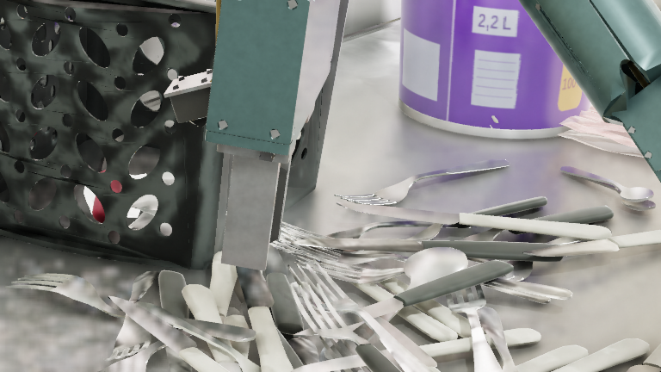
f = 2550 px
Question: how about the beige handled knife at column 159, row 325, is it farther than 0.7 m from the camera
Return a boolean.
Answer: True

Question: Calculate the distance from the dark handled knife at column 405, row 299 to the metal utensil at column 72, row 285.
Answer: It's about 0.21 m.

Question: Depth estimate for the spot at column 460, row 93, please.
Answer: That's 1.98 m.

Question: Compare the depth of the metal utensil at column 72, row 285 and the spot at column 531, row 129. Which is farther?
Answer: That's the spot at column 531, row 129.

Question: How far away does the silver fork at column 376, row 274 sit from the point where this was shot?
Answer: Depth: 1.65 m.

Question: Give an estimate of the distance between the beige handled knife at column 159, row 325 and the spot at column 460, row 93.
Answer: Estimated: 0.53 m.

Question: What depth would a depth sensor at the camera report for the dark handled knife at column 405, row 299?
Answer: It's roughly 1.58 m from the lens.

